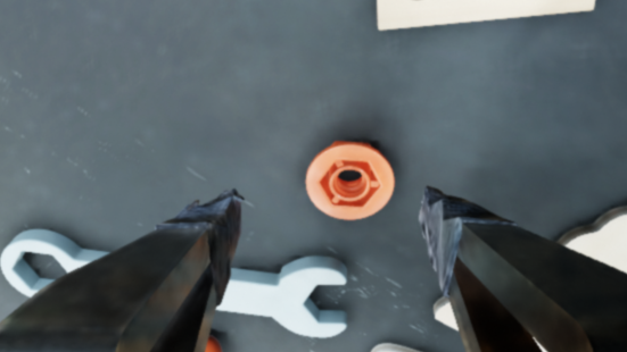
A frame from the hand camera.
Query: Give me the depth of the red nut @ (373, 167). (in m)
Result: 0.193 m.
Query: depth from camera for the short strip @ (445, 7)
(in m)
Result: 0.171 m.
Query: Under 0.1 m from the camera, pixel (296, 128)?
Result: No.
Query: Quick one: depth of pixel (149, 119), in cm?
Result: 20.3 cm.
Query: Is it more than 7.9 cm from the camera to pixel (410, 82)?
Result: Yes.
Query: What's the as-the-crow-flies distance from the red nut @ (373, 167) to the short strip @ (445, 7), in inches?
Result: 2.4 in.
